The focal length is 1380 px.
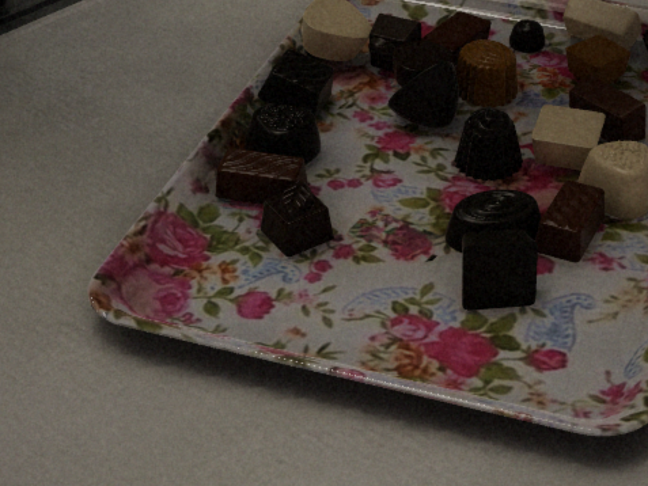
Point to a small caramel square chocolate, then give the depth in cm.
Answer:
(584,61), 61.9 cm

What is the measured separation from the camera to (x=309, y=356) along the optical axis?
0.49 metres

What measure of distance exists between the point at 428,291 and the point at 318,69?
14.3cm

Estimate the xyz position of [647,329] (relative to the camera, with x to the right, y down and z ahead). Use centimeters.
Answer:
(11.6, 3.1, 49.1)

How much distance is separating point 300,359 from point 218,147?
5.54 inches

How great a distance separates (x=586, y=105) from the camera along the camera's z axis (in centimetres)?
59.1

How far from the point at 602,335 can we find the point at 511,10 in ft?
0.79

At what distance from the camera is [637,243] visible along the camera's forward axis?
53.8 cm

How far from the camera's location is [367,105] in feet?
2.05

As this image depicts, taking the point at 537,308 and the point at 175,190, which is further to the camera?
the point at 175,190

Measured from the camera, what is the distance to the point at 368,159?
1.932 ft

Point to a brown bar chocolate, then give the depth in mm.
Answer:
[567, 216], 529 mm

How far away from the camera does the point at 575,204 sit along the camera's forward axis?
536 millimetres

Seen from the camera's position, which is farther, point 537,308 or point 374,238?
point 374,238

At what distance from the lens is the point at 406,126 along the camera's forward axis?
60.8cm

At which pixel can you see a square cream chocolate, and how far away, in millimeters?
(579,133), 572 millimeters

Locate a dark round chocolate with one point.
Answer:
(485, 136)

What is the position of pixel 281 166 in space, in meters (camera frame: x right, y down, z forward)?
(-0.017, -0.031, 0.559)

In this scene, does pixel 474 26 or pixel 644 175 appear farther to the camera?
pixel 474 26

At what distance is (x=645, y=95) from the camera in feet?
2.05

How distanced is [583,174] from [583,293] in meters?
0.07
